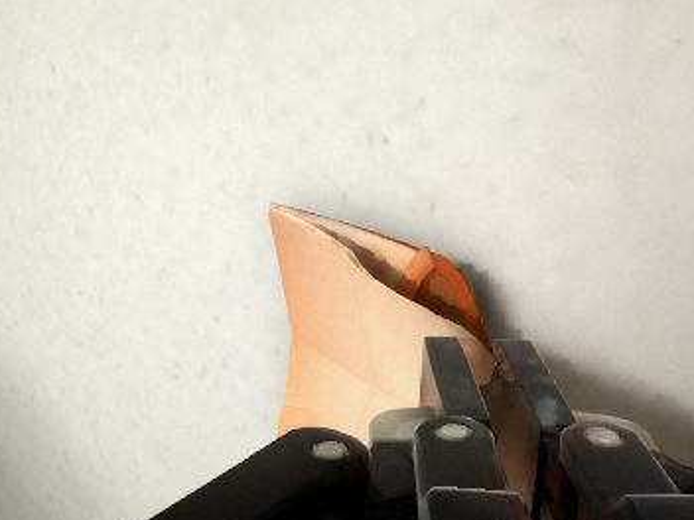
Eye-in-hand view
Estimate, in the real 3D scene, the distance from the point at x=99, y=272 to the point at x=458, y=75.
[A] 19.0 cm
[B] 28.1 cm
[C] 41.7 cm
[A] 19.0 cm
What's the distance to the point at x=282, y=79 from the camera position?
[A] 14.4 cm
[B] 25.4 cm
[B] 25.4 cm
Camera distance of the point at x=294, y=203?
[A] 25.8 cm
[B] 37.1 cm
[A] 25.8 cm
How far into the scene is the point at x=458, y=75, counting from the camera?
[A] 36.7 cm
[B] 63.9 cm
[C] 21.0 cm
[C] 21.0 cm
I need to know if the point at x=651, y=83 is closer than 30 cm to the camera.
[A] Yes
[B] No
[A] Yes
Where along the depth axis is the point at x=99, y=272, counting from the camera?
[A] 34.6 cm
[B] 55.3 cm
[A] 34.6 cm
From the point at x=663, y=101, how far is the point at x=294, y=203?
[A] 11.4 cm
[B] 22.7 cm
[A] 11.4 cm
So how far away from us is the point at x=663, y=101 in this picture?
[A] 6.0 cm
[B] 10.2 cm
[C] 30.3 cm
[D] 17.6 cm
[D] 17.6 cm
